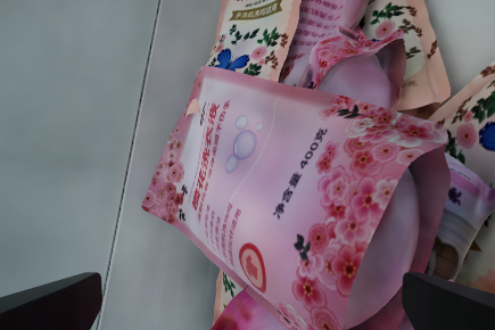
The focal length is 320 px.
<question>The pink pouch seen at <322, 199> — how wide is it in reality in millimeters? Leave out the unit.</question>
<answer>119</answer>
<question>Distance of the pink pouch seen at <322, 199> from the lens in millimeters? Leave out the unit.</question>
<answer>130</answer>
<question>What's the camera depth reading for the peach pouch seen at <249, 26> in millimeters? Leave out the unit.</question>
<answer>279</answer>
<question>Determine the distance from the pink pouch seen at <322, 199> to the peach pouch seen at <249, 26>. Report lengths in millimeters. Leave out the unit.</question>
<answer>203</answer>
